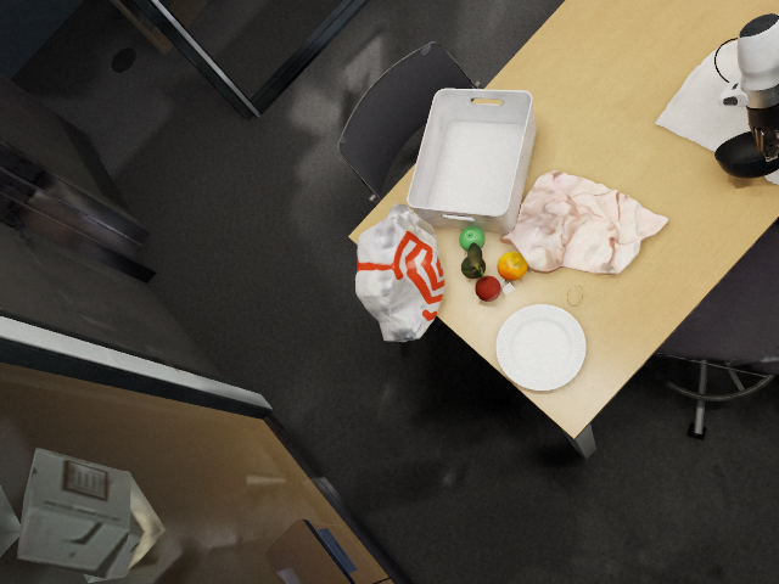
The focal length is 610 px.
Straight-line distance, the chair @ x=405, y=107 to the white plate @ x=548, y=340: 88 centimetres.
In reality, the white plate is 23 centimetres wide.
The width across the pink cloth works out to 34 centimetres.
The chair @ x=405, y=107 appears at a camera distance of 198 centimetres.
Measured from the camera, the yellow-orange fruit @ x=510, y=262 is 169 centimetres away.
